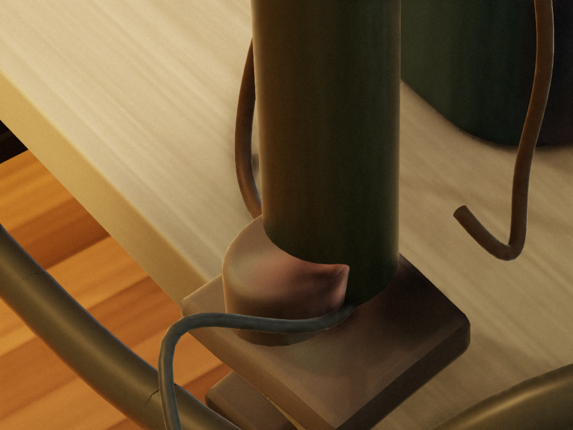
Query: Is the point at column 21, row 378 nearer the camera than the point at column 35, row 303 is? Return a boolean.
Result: False
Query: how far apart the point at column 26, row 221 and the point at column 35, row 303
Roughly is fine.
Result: Straight line: 45 inches.
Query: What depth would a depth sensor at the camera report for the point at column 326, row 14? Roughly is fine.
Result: Looks like 21 inches.
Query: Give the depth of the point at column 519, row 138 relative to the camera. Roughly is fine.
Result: Maybe 27 inches.
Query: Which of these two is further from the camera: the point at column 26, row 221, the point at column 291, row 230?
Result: The point at column 26, row 221 is further.
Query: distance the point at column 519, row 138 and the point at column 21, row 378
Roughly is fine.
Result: Straight line: 43 inches.
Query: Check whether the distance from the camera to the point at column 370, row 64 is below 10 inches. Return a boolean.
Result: False
